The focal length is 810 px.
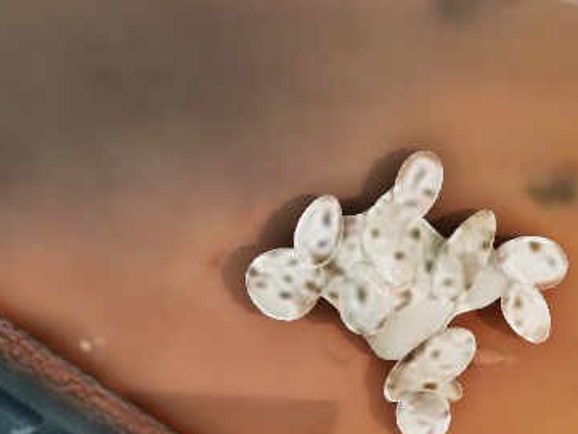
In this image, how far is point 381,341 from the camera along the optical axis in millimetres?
196

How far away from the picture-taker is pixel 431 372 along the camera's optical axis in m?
0.20

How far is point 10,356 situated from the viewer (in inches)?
7.99

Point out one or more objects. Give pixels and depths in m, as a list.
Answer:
- speckled egg-shaped disc (419, 423): 0.202 m

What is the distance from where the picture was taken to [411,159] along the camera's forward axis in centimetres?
18.5

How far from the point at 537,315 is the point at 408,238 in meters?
0.04

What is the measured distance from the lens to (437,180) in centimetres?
18.5

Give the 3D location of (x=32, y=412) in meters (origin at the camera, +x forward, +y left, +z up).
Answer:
(0.202, 0.060, -0.046)

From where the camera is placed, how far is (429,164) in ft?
0.61

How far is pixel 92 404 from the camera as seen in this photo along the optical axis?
206mm

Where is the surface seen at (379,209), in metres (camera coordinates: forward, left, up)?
(0.187, -0.021, 0.002)

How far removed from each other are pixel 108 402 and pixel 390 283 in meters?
0.08

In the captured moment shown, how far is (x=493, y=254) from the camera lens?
18.8 cm
